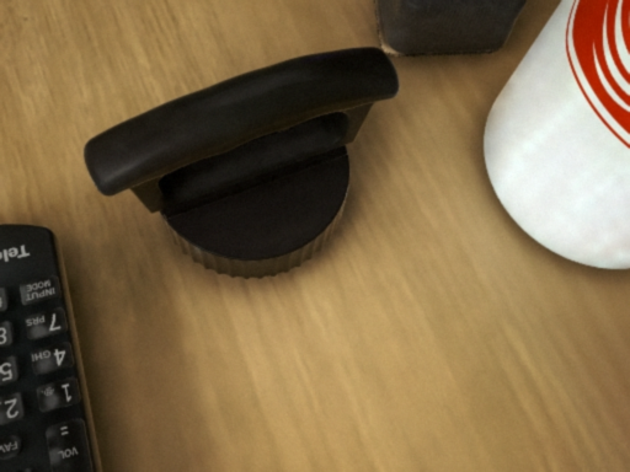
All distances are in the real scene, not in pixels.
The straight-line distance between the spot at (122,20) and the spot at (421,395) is 19 cm.
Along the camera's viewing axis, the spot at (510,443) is 20 cm out.
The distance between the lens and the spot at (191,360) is 20 cm.
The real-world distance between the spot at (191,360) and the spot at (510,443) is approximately 11 cm.
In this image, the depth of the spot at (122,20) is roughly 24 cm.
